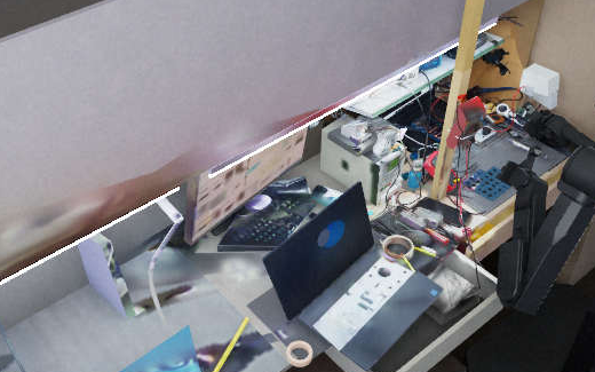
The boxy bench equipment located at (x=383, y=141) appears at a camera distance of 2.3 meters.
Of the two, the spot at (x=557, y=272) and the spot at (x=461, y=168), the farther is the spot at (x=461, y=168).
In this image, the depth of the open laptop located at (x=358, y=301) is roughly 2.1 meters.
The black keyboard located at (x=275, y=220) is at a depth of 2.3 meters.
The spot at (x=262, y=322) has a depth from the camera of 2.1 meters.
